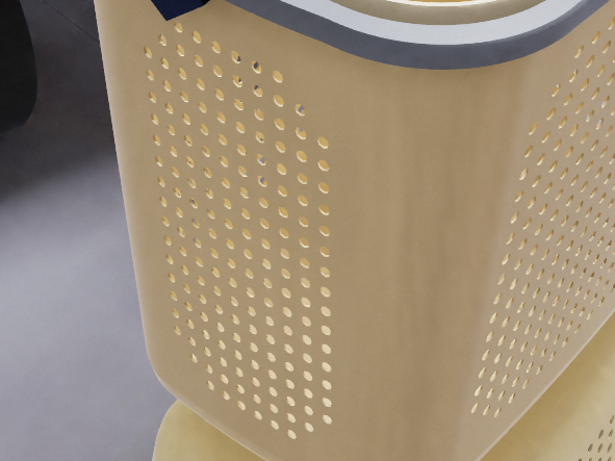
camera proximity the large cream basket near <392, 287> vs the spot at <87, 236>: The large cream basket near <392, 287>
the spot at <546, 242> z distance from camera: 829 mm
camera-to-spot at <213, 101> distance: 760 mm
